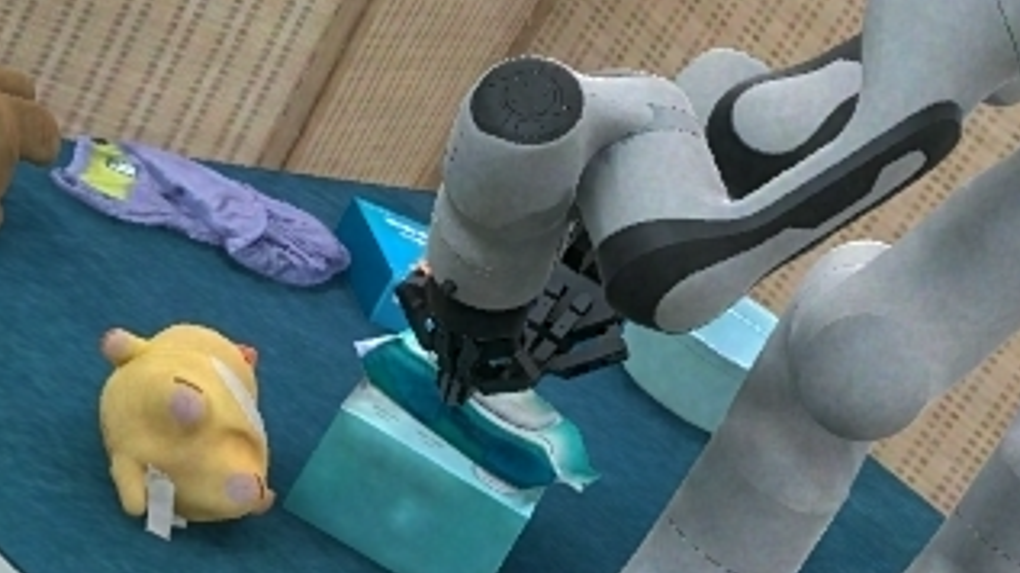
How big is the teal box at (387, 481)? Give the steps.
Actual size ≈ 16.2 cm
Edge pixels: (318, 440), (507, 553)
Size in the image = sqrt((507 - 318)^2 + (553 - 440)^2) = 220 px
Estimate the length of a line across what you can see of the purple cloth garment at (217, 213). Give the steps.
Actual size ≈ 26.4 cm
Edge pixels: (74, 158), (346, 264)
Size in the image = sqrt((346 - 74)^2 + (264 - 158)^2) = 292 px
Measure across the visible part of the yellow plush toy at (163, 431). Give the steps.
Actual size ≈ 10.6 cm
Edge pixels: (103, 438), (260, 420)
Size in the image = sqrt((260 - 103)^2 + (438 - 420)^2) = 158 px
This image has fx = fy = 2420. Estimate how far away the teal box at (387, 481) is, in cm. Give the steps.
Distance = focal length * actual size / size in the image = 2420 * 16.2 / 220 = 178.2 cm
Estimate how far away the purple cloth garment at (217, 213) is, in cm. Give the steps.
Distance = focal length * actual size / size in the image = 2420 * 26.4 / 292 = 218.8 cm
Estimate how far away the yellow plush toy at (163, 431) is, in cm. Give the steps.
Distance = focal length * actual size / size in the image = 2420 * 10.6 / 158 = 162.4 cm
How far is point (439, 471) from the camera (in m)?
1.795
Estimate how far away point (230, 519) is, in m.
1.747
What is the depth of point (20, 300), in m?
1.860
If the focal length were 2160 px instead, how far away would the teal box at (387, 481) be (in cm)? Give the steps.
Distance = focal length * actual size / size in the image = 2160 * 16.2 / 220 = 159.1 cm
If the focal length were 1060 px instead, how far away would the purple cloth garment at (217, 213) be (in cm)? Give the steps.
Distance = focal length * actual size / size in the image = 1060 * 26.4 / 292 = 95.8 cm
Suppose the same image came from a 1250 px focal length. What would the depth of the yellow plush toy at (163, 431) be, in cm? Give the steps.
Distance = focal length * actual size / size in the image = 1250 * 10.6 / 158 = 83.9 cm
